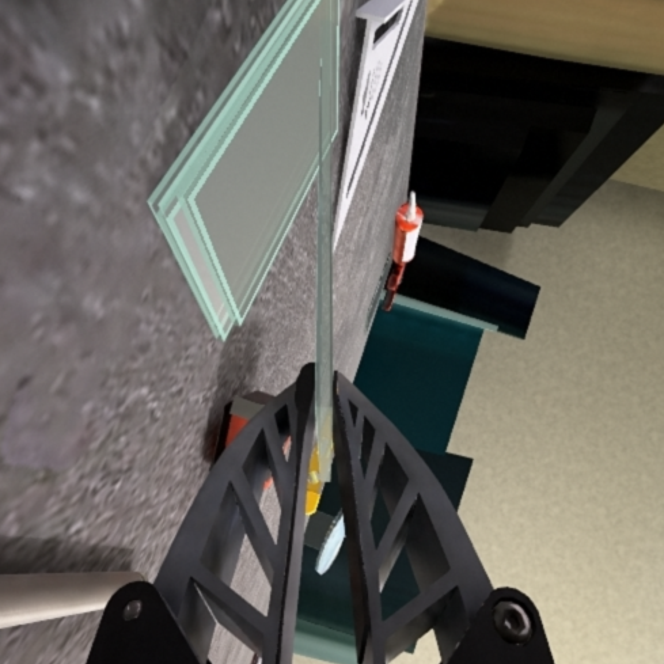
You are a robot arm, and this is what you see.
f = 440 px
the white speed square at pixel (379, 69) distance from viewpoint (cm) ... 34.7
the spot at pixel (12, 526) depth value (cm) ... 12.5
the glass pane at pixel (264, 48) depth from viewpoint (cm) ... 17.5
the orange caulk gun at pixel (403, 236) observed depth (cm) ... 95.0
